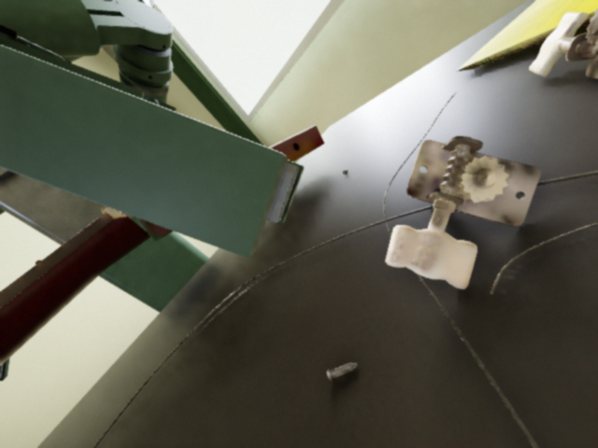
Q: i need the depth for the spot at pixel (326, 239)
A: ~5 inches
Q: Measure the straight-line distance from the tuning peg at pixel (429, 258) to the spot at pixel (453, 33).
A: ~42 inches
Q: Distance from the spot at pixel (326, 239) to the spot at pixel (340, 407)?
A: ~3 inches
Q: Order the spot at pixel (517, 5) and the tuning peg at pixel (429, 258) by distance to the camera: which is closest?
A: the tuning peg at pixel (429, 258)
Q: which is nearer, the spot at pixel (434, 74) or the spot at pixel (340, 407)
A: the spot at pixel (340, 407)
